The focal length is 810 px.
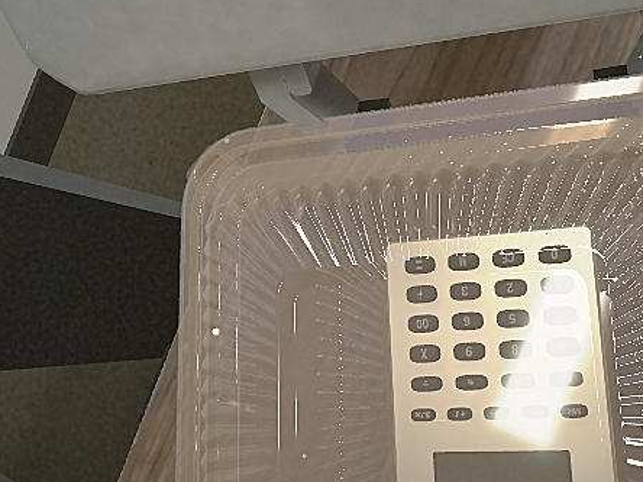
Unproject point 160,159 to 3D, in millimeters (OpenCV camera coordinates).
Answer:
(-272, -139, 1391)

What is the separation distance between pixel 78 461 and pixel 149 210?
810mm

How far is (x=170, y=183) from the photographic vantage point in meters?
1.379

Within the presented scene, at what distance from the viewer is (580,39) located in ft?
1.013

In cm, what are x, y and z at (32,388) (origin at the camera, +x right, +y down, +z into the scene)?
(-48.6, 24.8, 143.4)

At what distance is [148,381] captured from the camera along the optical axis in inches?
53.39

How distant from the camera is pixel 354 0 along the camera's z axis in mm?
161

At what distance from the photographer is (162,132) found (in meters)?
1.395

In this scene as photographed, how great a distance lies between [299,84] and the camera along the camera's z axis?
0.189 m

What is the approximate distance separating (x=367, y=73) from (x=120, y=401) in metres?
1.136

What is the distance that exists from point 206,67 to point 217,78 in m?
1.218

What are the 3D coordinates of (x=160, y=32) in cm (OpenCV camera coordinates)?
(-3.5, -4.6, 17.7)

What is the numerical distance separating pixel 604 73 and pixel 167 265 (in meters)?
0.621

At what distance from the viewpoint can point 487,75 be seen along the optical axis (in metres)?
0.321

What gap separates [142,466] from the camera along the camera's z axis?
0.360 meters

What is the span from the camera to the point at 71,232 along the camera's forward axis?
0.634 m
